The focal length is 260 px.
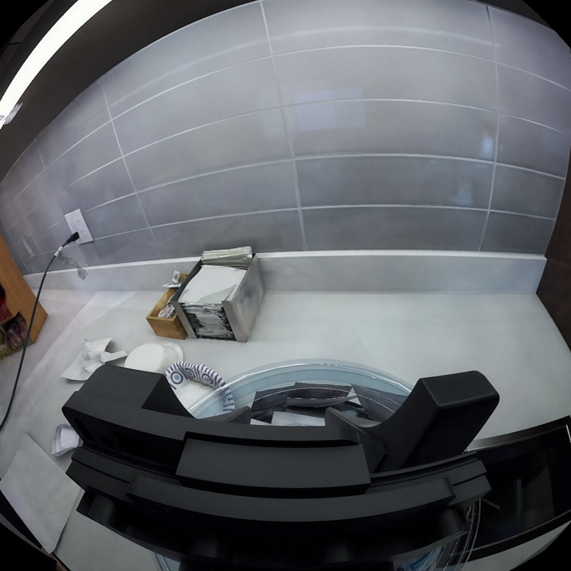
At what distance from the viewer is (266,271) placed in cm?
58.4

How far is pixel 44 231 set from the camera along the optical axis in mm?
711

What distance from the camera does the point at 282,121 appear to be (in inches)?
15.41

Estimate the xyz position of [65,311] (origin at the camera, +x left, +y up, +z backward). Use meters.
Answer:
(0.852, -0.100, -0.729)

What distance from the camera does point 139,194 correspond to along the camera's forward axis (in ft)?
1.77

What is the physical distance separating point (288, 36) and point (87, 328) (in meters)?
0.90

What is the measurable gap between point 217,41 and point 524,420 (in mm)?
834

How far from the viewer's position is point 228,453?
0.109 ft

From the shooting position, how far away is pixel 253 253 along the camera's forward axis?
0.56 meters

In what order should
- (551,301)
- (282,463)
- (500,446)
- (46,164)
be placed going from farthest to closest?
1. (46,164)
2. (551,301)
3. (500,446)
4. (282,463)

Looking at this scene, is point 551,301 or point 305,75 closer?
point 305,75

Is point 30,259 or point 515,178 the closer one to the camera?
point 515,178

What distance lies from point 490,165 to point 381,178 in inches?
9.14

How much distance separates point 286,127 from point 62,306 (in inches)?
41.59

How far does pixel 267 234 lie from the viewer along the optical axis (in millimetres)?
549

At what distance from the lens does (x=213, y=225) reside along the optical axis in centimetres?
56.0

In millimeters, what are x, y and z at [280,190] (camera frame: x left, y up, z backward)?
(10, 186, -480)
